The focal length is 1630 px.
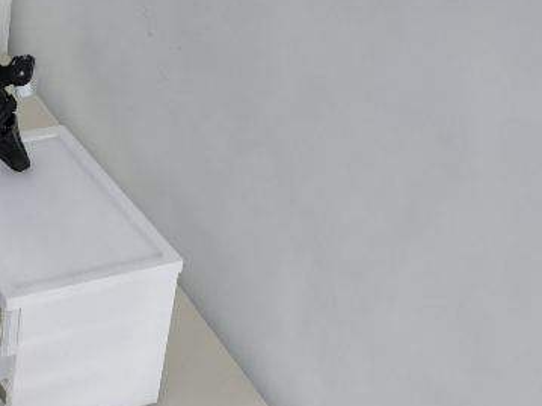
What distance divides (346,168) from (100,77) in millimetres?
729

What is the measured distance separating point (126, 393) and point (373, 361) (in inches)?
14.49

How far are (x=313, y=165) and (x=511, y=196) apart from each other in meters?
0.40

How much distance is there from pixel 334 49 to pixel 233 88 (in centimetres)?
27.1

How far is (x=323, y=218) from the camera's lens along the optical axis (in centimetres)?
203.9

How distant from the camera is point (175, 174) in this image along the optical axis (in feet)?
7.86

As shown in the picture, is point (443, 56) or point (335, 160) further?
point (335, 160)

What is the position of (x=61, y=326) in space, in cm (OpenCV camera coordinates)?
(-26.2, 15.4, 202.2)

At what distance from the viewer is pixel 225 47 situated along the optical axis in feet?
7.24

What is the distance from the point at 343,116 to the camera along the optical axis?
6.455 ft

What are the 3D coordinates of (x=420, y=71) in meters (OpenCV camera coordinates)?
(0.164, -0.144, 1.815)

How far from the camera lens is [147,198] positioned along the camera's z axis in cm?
249.6

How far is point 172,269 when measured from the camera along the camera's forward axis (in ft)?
6.81

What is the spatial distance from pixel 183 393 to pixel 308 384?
0.647 ft

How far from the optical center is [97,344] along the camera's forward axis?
2.08m

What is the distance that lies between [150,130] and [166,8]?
0.20 metres

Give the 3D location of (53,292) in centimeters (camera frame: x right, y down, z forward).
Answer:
(-26.6, 10.9, 198.2)

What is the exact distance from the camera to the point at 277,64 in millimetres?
2091

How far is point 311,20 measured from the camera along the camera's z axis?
200.2 centimetres

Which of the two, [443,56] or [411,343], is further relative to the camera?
[411,343]
